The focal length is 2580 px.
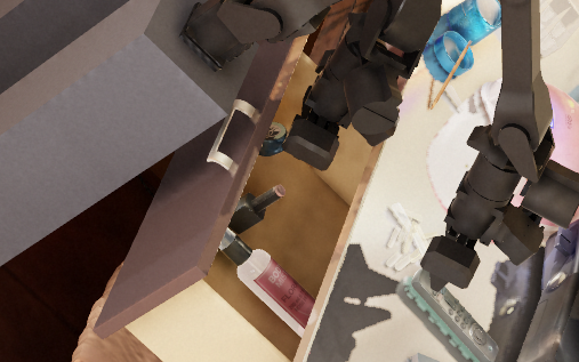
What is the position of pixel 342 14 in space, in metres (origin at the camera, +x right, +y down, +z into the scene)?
(0.075, -0.238, 3.682)

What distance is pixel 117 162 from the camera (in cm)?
307.9

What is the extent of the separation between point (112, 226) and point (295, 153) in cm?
100.5

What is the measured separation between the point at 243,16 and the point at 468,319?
48.0 cm

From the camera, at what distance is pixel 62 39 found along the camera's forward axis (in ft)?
11.684

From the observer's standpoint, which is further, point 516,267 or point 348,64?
point 516,267

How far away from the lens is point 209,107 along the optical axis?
2.989 meters

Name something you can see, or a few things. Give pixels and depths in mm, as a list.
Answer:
- remote control (447, 299): 3095 mm
- tall bottle (276, 279): 3154 mm

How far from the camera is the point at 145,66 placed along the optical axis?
2974 millimetres

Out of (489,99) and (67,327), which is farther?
(67,327)

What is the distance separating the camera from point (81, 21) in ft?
11.588

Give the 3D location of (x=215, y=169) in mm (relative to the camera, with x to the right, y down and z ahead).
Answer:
(-88, -14, 3067)

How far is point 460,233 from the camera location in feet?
9.838

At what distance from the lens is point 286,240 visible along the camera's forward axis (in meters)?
3.274

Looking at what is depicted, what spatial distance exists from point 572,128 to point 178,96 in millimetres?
583

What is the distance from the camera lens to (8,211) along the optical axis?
317.5cm

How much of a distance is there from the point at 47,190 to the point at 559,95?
0.683 meters

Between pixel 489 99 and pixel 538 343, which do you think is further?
pixel 489 99
